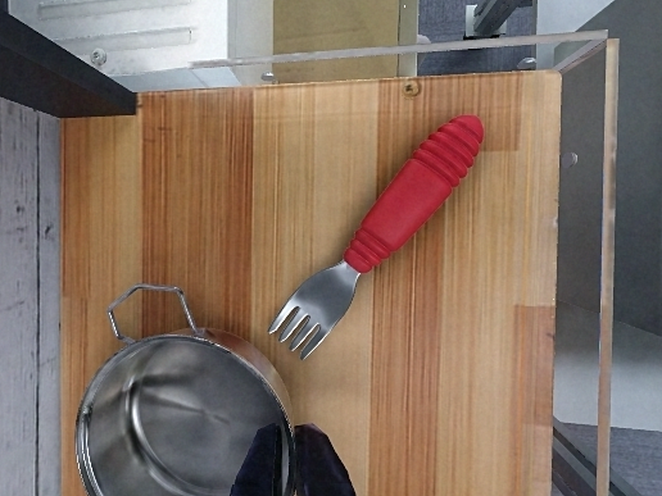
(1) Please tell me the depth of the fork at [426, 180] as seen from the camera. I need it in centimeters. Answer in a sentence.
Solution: The fork at [426, 180] is at a depth of 13.7 cm.
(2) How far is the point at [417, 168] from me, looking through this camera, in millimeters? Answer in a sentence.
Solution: Looking through the camera, the point at [417, 168] is about 137 mm away.
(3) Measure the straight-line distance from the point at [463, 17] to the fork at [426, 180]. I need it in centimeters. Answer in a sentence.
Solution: From the point at [463, 17] to the fork at [426, 180] it is 70.6 cm.
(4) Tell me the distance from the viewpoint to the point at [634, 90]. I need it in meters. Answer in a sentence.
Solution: The estimated depth of the point at [634, 90] from the camera is 0.357 m.
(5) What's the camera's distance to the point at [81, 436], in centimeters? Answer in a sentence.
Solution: The depth of the point at [81, 436] is 13.3 cm.
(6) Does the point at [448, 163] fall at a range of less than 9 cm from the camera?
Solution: no
